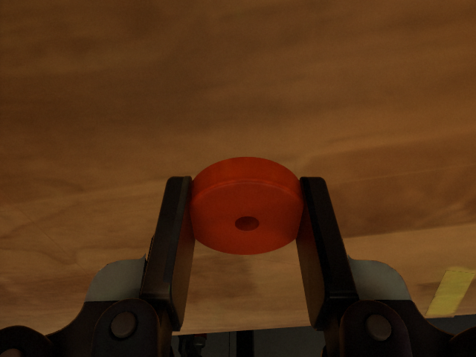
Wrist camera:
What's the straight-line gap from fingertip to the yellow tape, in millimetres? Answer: That's about 280 mm.
